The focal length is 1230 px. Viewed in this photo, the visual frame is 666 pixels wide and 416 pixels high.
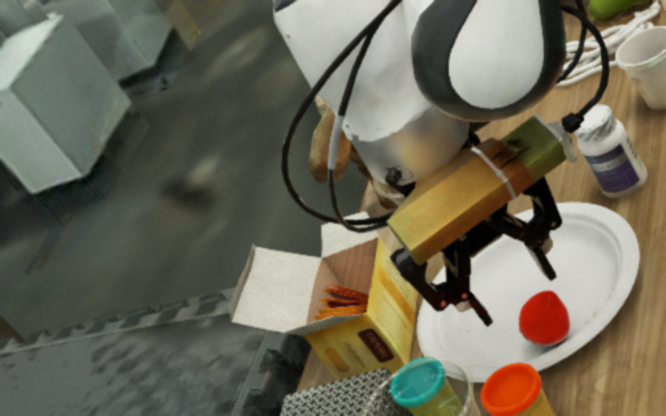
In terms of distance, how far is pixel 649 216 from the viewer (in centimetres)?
113.4

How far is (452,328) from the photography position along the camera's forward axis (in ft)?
3.795

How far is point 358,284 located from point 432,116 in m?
0.372

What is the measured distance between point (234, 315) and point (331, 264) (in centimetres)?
12.7

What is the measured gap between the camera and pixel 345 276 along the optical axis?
1.234 m

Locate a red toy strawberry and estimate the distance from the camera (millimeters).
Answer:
(545, 310), 1046 millimeters

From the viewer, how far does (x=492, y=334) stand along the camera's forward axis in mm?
1124

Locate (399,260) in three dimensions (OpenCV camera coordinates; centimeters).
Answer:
(5.4, 4.2, 98.7)

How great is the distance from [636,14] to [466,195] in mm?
592

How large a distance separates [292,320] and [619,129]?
1.159ft

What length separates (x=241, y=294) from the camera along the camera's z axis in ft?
3.835

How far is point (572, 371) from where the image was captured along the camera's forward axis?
1038 millimetres

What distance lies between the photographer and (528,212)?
1195 mm

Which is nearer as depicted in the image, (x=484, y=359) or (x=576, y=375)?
(x=576, y=375)

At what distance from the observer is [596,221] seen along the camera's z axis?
1.136m

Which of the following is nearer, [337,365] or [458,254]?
[458,254]

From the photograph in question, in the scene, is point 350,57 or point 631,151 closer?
point 350,57

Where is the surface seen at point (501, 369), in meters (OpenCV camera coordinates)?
(0.137, 0.131, 1.001)
